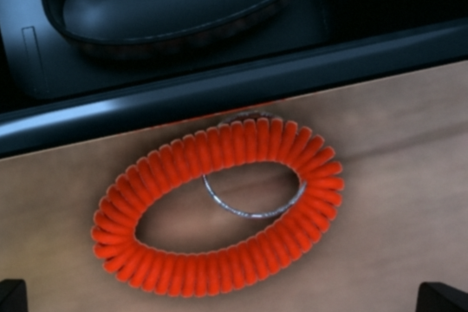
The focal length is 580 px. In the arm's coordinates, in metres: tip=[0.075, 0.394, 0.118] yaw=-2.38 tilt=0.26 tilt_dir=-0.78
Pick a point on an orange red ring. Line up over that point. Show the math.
Orange red ring: at (132, 261)
Spot straight below the gripper: (216, 281)
Gap right in the picture ≈ -0.020 m
Gap up in the picture ≈ 0.004 m
Picture right, in the arm's axes = (cos(yaw), sin(yaw)) = (cos(-2.38), sin(-2.38)) = (-0.724, -0.690)
Picture up, in the arm's axes = (-sin(yaw), cos(yaw)) = (0.690, -0.724)
Move = gap right · picture right + gap up · picture up = -0.020 · (-0.724, -0.690) + 0.004 · (0.690, -0.724) = (0.017, 0.011) m
Goal = tip + move = (0.075, 0.394) + (0.017, 0.011) = (0.092, 0.405) m
Distance to move = √(0.017² + 0.011²) = 0.02025 m
Already lined up (within 0.02 m)? 0.02025 ≥ 0.02, so no
